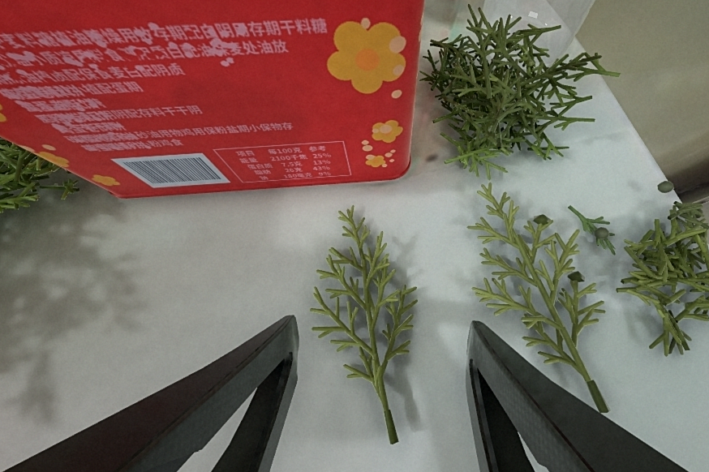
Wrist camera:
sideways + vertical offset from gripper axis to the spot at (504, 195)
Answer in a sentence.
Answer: It's 62 millimeters to the right and 31 millimeters up in the gripper's frame.
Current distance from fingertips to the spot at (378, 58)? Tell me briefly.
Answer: Estimated at 96 millimeters.
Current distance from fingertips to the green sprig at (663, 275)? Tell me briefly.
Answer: Estimated at 133 millimeters.
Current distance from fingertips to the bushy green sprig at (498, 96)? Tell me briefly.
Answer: Estimated at 135 millimeters.
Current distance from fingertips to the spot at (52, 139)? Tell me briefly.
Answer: Estimated at 159 millimeters.
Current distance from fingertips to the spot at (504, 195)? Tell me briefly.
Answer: Estimated at 95 millimeters.
